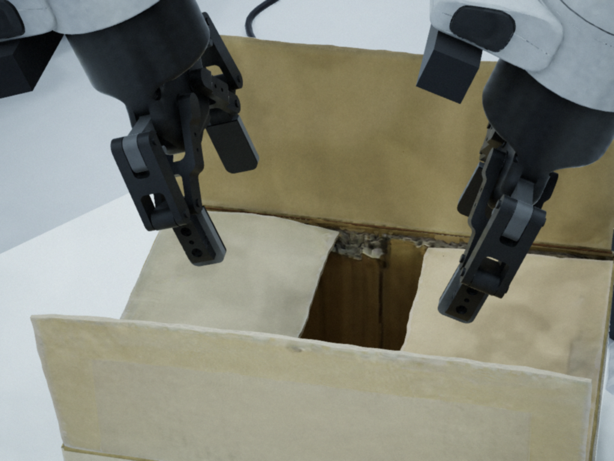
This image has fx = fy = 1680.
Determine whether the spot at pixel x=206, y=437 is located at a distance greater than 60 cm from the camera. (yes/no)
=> Yes
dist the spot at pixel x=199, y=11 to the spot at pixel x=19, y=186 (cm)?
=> About 152.6 cm
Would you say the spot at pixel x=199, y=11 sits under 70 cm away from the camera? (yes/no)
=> No
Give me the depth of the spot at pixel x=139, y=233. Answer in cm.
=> About 139.6 cm
